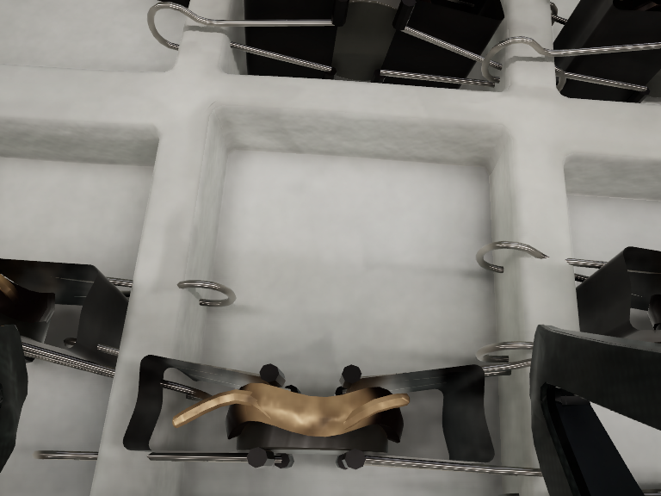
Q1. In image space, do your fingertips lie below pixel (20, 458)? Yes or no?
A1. No

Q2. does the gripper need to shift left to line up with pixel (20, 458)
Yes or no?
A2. Yes

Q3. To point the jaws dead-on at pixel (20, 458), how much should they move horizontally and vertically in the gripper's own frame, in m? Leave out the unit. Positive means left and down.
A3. +0.076, +0.052

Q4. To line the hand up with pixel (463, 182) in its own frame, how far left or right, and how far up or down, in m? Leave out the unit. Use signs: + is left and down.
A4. -0.055, -0.015

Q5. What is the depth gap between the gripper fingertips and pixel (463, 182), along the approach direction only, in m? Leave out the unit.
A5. 0.093

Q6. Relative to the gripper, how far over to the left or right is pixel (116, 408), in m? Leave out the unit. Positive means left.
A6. +0.042

